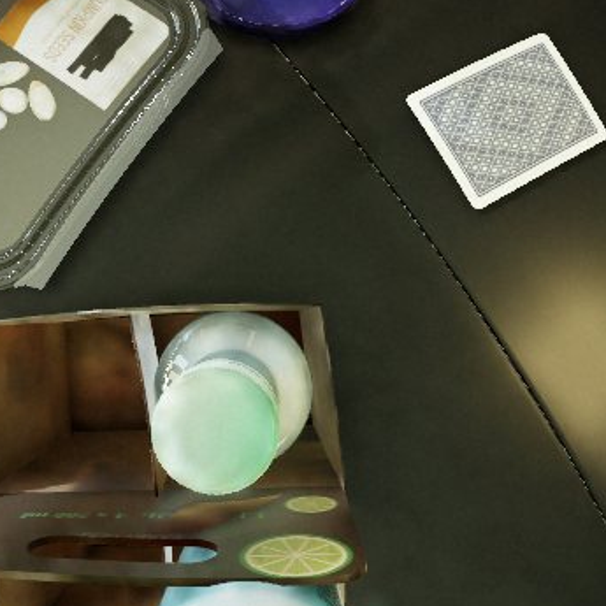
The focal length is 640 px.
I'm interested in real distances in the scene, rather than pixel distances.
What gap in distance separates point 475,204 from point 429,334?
65 millimetres

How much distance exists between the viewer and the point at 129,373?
28.0cm

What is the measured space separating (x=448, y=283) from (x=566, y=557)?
15.6 cm

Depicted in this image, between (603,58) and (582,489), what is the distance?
22.7 centimetres

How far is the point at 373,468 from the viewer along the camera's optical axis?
0.288m

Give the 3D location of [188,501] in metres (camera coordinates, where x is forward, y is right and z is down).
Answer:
(0.167, -0.032, 0.054)

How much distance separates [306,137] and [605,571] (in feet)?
0.888

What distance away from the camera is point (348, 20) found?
292mm

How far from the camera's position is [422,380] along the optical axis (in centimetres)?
29.0

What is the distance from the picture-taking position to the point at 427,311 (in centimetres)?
29.1

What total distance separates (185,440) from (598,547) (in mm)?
272

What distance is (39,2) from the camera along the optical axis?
27.9cm

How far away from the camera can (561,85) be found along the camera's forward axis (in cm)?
29.5

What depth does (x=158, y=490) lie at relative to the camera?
0.569 ft

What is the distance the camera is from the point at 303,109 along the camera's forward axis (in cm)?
28.9

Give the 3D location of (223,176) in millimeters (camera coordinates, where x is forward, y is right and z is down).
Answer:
(287, -35, -58)

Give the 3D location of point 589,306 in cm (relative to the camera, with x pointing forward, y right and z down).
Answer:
(29.6, 14.2, -0.3)
